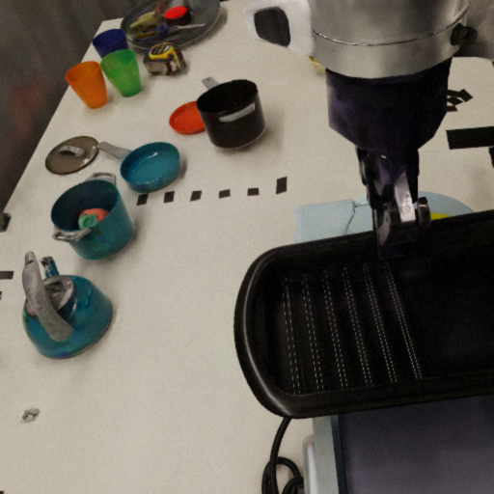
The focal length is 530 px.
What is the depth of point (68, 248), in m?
0.898
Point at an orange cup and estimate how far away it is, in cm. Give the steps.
Pixel: (95, 83)
Edge pixels: (80, 63), (95, 108)
Apparent size = √((95 − 80)² + (108 − 63)²) = 47 px
True size ≈ 10.1 cm
Distance = focal length × true size ÷ apparent size = 530 × 10.1 ÷ 47 = 113.9 cm
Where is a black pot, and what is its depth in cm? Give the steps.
Pixel: (244, 116)
Edge pixels: (200, 117), (261, 103)
Apparent size = √((261 − 200)² + (117 − 103)²) = 63 px
True size ≈ 10.9 cm
Distance = focal length × true size ÷ apparent size = 530 × 10.9 ÷ 63 = 91.7 cm
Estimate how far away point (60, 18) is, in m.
1.800
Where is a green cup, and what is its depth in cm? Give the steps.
Pixel: (125, 79)
Edge pixels: (115, 51), (127, 97)
Apparent size = √((127 − 115)² + (97 − 51)²) = 48 px
True size ≈ 10.0 cm
Distance = focal length × true size ÷ apparent size = 530 × 10.0 ÷ 48 = 110.4 cm
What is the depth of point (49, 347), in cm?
73.3
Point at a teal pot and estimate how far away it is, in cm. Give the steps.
Pixel: (79, 195)
Edge pixels: (75, 185), (104, 258)
Apparent size = √((104 − 75)² + (258 − 185)²) = 79 px
True size ≈ 13.3 cm
Distance = focal length × true size ÷ apparent size = 530 × 13.3 ÷ 79 = 89.2 cm
